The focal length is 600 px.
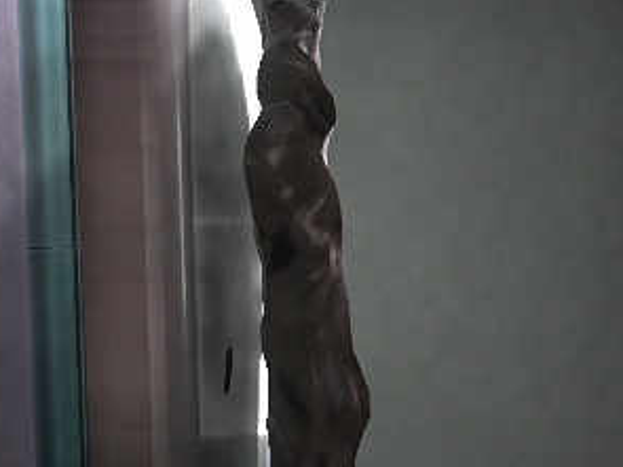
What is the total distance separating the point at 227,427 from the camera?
175 mm

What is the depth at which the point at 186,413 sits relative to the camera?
0.426 ft

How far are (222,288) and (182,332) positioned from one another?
0.044m

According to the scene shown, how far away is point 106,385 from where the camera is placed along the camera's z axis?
126mm

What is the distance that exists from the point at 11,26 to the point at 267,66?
1.82 inches

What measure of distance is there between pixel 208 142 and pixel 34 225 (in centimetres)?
5.0

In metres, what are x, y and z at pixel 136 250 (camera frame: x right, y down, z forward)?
(-0.037, 0.004, 0.126)

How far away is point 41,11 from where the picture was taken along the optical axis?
11.7 centimetres

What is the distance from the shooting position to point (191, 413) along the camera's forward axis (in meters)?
0.131

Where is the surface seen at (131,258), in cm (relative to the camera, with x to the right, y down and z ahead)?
(-3.8, 0.6, 12.6)

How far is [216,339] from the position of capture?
160 mm

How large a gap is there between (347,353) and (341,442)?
15 mm

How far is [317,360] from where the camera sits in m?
0.090

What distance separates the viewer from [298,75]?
0.114 metres
